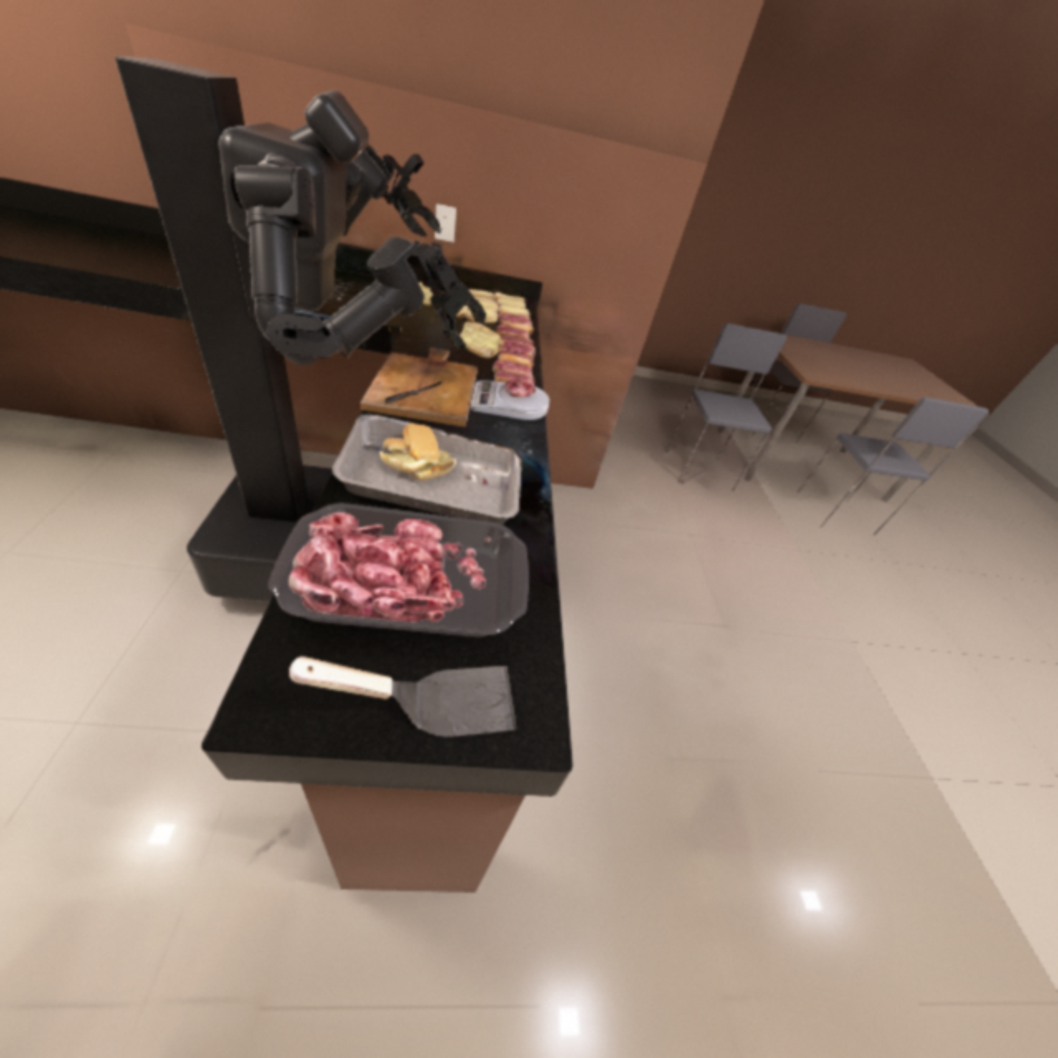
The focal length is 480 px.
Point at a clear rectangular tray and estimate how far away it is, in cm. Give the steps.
Position in the image: (485, 609)
Edge pixels: (279, 556), (528, 584)
Size in pixels = sqrt((528 - 279)**2 + (584 - 556)**2) = 251 px
Physical size ~ 43.0 cm
Depth = focal length * physical size / size in pixels = 480 * 43.0 / 251 = 82.2 cm
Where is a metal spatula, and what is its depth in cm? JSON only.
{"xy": [491, 708], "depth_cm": 74.6}
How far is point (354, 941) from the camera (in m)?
1.25
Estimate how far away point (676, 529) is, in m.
2.74
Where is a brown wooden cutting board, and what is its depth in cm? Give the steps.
Position in the image: (445, 409)
Edge pixels: (377, 375), (472, 391)
Size in pixels = sqrt((472 - 377)**2 + (391 - 375)**2) = 96 px
Physical size ~ 27.7 cm
Depth = focal length * physical size / size in pixels = 480 * 27.7 / 96 = 138.5 cm
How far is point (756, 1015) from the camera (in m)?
1.28
